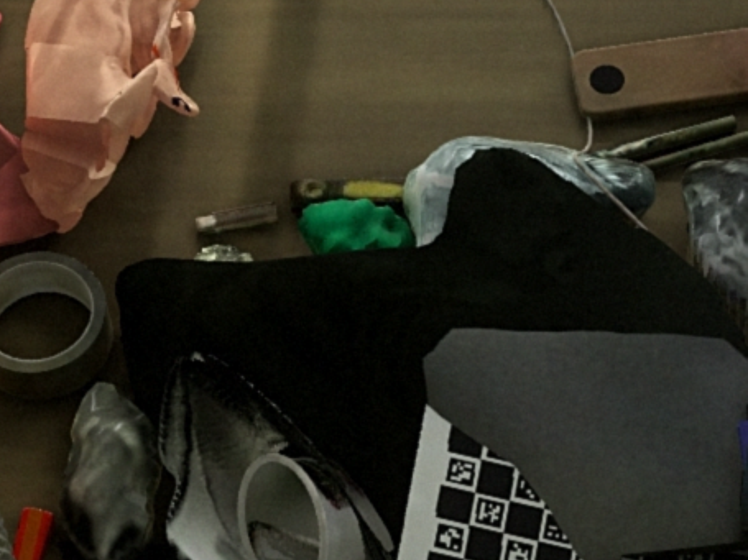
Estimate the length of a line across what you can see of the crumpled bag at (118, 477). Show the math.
Actual size ≈ 6.6 cm
Opposite edges: (64, 471), (159, 483)
Size in pixels = √((159 - 64)² + (483 - 471)²) = 96 px
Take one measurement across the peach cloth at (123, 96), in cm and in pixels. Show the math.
Actual size ≈ 11.4 cm
Opposite edges: (26, 91), (192, 100)
Size in pixels = √((192 - 26)² + (100 - 91)²) = 166 px
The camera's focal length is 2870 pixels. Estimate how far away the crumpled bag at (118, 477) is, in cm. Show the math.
Distance from the camera = focal length × actual size / size in pixels = 2870 × 6.6 / 96 = 197.3 cm
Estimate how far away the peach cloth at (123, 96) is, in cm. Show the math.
Distance from the camera = focal length × actual size / size in pixels = 2870 × 11.4 / 166 = 197.1 cm
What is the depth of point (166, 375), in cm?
186.0
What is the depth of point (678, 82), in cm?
201.8
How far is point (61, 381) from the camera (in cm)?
192.5
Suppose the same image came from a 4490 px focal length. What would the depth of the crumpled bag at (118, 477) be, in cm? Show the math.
Distance from the camera = focal length × actual size / size in pixels = 4490 × 6.6 / 96 = 308.7 cm
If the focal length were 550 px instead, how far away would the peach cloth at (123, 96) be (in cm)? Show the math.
Distance from the camera = focal length × actual size / size in pixels = 550 × 11.4 / 166 = 37.8 cm
